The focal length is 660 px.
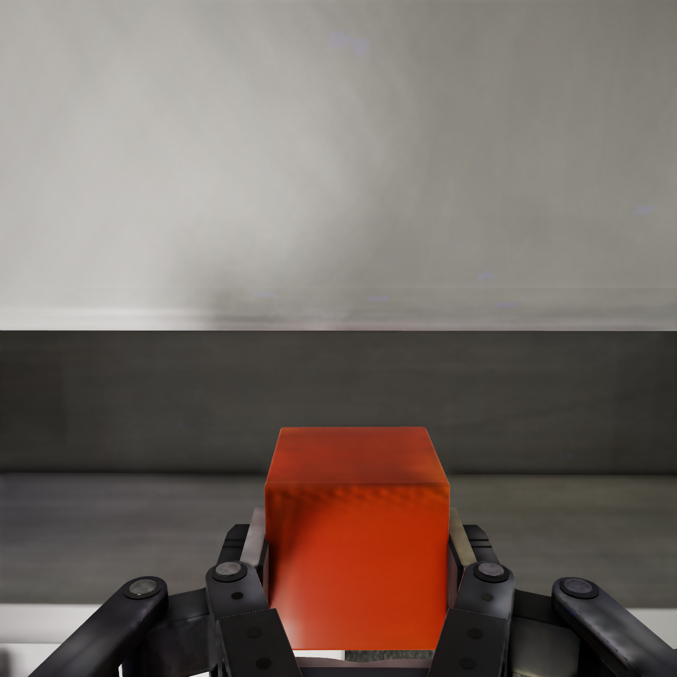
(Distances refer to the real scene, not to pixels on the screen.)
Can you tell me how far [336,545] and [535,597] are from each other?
0.052 meters

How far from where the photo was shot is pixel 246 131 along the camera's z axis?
0.511ft

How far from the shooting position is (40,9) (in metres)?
0.152

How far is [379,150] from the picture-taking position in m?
0.156

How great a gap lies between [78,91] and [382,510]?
0.421ft

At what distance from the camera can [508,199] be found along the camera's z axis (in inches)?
6.21

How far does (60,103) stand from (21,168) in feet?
0.060

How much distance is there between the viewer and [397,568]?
0.177m

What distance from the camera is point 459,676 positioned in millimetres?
114

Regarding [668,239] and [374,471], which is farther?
[374,471]

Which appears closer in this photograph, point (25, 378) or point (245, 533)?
point (245, 533)

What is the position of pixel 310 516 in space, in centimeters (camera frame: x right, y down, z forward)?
(-0.8, 4.7, 17.4)

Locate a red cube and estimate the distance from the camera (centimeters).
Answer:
[321, 528], 17.5 centimeters

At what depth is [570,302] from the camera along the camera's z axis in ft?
0.531

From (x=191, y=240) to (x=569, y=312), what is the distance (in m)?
0.095

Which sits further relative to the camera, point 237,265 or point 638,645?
point 237,265

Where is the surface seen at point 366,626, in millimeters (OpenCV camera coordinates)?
(8, 79, 180)

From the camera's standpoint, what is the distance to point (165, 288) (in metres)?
0.163
